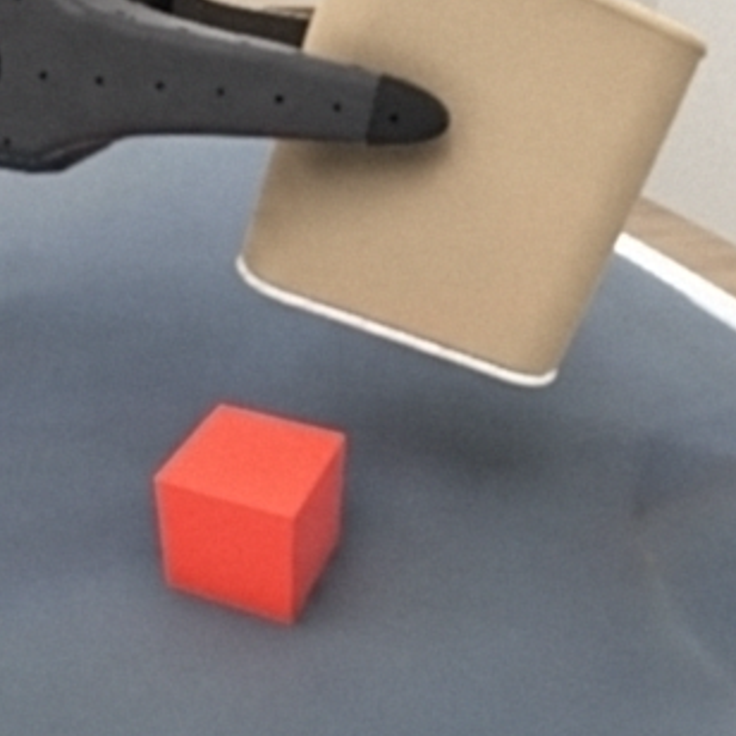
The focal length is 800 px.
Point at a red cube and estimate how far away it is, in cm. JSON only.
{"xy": [287, 483], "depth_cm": 15.7}
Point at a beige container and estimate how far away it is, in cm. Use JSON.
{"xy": [407, 242], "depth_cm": 15.2}
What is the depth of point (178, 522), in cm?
16.0
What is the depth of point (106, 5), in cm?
11.6
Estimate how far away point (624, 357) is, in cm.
27.6
